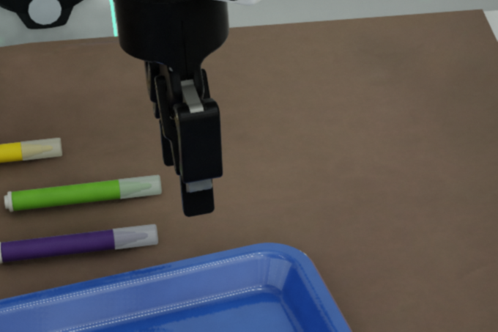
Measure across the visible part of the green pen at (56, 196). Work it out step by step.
Actual size: about 9.4 cm
Edges: (4, 202), (119, 189)
Apparent size = sqrt((119 - 4)^2 + (202 - 189)^2) = 116 px
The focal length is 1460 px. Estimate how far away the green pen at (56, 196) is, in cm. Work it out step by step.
Depth = focal length * actual size / apparent size = 1460 * 9.4 / 116 = 118.3 cm
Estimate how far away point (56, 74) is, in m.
1.383
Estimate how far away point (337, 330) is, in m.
1.022
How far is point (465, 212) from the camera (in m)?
1.177
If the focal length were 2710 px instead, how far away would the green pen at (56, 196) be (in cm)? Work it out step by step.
Depth = focal length * actual size / apparent size = 2710 * 9.4 / 116 = 219.6 cm
